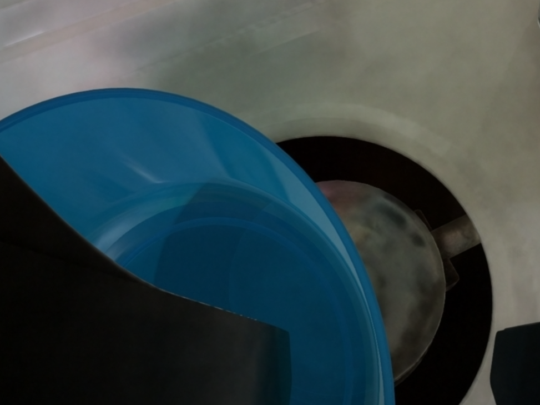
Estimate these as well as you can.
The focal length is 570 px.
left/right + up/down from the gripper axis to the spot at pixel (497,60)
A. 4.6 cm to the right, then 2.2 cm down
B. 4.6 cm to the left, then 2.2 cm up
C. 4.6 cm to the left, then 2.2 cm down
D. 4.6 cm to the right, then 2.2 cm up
D. 4.6 cm to the right, then 2.2 cm up
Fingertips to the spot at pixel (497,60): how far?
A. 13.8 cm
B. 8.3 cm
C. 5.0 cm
A. 13.8 cm
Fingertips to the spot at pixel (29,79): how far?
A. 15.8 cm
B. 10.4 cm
A. 15.8 cm
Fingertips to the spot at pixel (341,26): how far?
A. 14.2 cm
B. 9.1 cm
A. 14.2 cm
